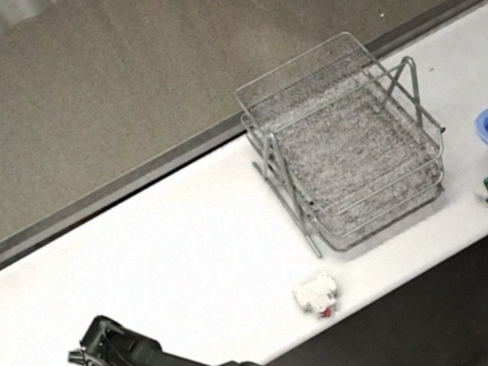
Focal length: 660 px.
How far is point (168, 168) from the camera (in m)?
1.48
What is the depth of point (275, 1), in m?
1.55
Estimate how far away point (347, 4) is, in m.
1.50
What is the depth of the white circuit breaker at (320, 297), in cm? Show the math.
Physical size: about 8.0 cm
Edge pixels: (300, 308), (337, 288)
Size in the image = sqrt((337 - 300)^2 + (308 - 288)^2) = 42 px
Distance = focal length * physical size / size in the image = 660 * 8.0 / 42 = 125.7 cm
